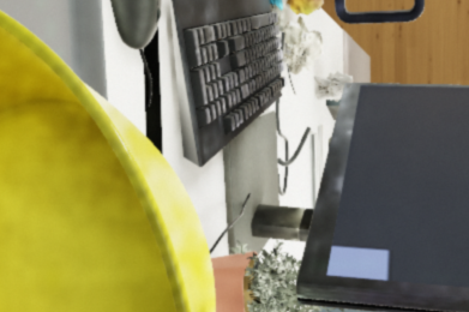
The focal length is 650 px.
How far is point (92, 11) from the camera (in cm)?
46.7
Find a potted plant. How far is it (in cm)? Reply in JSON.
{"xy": [244, 282], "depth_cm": 67.5}
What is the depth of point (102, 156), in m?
0.20
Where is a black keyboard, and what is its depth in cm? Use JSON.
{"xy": [226, 35], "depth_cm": 74.0}
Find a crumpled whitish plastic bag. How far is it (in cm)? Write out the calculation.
Location: (296, 36)
Endpoints: (300, 15), (305, 68)
Size in the image = √((305 - 300)² + (68 - 15)²) = 53 px
True size ≈ 10.4 cm
Distance from the camera = focal length × true size / size in the image = 650 × 10.4 / 53 = 127.5 cm
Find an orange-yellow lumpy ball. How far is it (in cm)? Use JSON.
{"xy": [311, 0], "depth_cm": 121.4}
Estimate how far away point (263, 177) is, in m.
0.99
